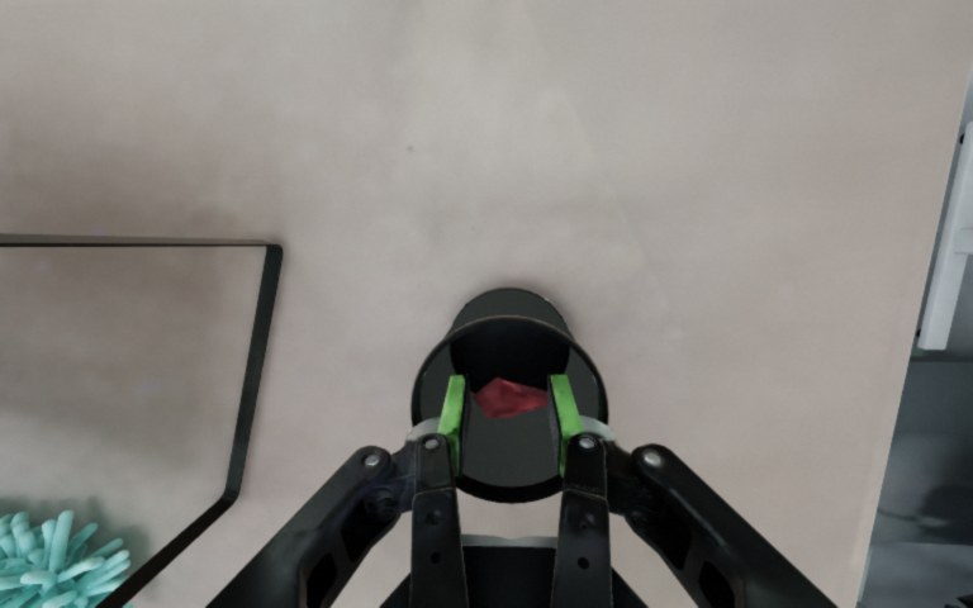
Question: What 3D move, in the hand's own frame, puts the fingertips on the spot at pixel (5, 490)? Round it.
Answer: 41 cm to the left; 15 cm down; 5 cm forward

Question: For a straight-on approach to the spot at pixel (404, 137), what lateral and vertical repositioning does the gripper need first? Round it.
Answer: 7 cm to the left; 11 cm up

Question: Please state the horizontal and vertical adjustment that aligns the gripper's axis with the spot at pixel (808, 576). Round it.
Answer: 22 cm to the right; 18 cm down

Question: The spot at pixel (404, 137): how far in front of the fingers, along the direction the hand points? Round it.
Answer: ~10 cm

